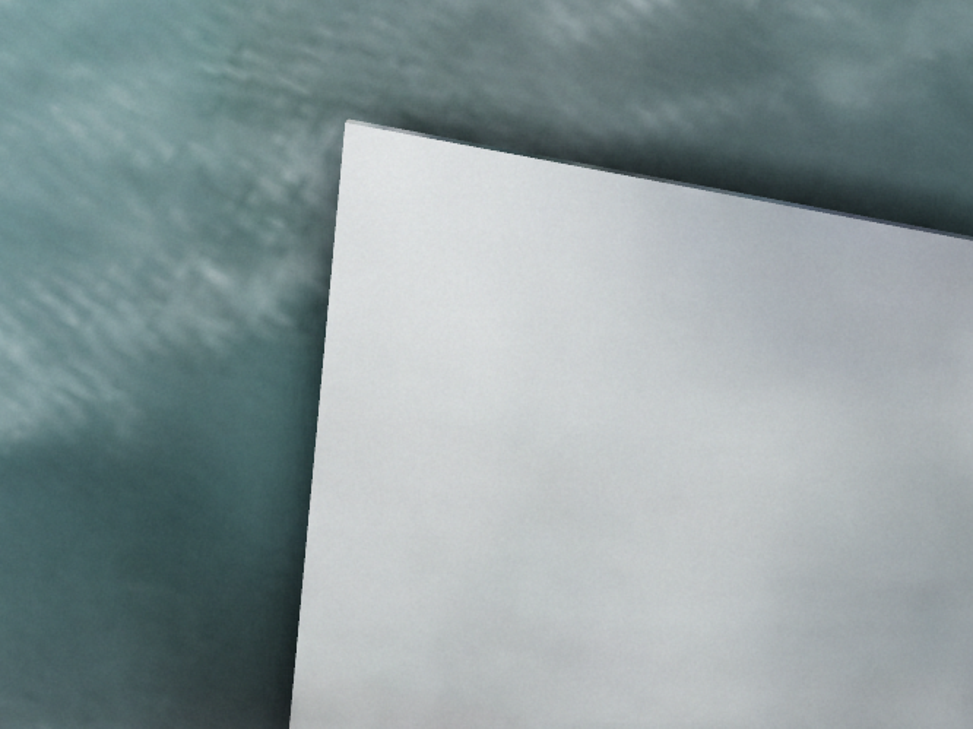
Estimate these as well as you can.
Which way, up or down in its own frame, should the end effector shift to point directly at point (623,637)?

The gripper should go down.

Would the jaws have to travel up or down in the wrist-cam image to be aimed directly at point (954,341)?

Shift up, then it points at point (954,341).

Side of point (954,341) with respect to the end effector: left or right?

Confirmed: right.

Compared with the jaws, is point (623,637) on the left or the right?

My answer: right.

